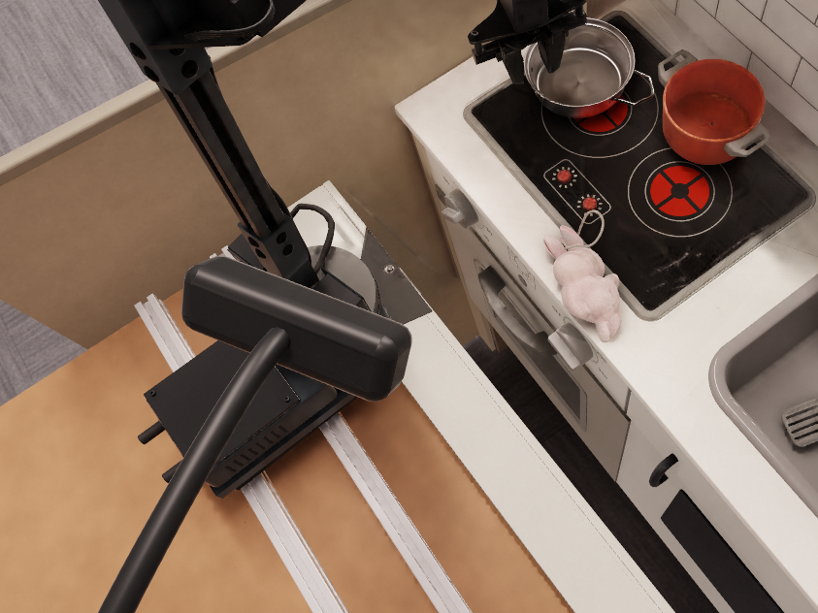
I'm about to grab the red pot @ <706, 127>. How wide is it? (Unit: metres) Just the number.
0.086

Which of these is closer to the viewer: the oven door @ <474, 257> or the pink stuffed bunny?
pink stuffed bunny

